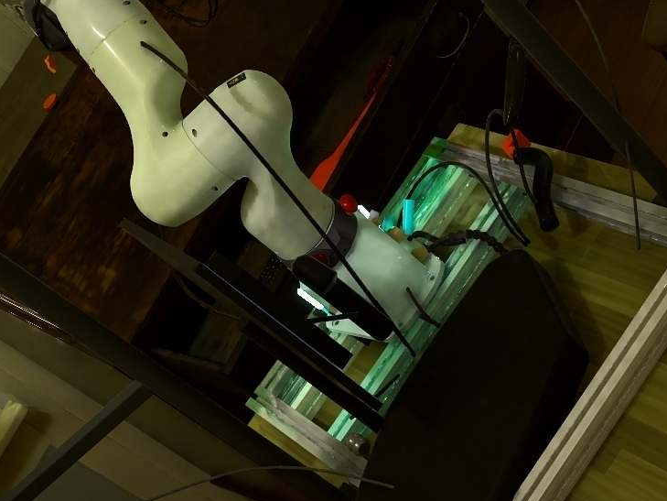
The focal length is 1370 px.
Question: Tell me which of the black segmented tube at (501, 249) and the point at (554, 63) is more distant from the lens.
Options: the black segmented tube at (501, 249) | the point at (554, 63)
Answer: the black segmented tube at (501, 249)

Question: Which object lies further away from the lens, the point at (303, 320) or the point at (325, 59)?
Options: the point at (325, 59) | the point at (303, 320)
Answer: the point at (325, 59)

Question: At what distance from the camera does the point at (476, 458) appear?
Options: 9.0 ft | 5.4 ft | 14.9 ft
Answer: 5.4 ft

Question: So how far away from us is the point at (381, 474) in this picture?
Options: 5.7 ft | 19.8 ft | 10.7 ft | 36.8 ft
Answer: 5.7 ft

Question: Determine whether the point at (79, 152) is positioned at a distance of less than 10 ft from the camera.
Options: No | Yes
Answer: Yes

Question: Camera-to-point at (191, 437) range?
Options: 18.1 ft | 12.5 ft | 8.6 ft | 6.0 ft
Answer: 8.6 ft

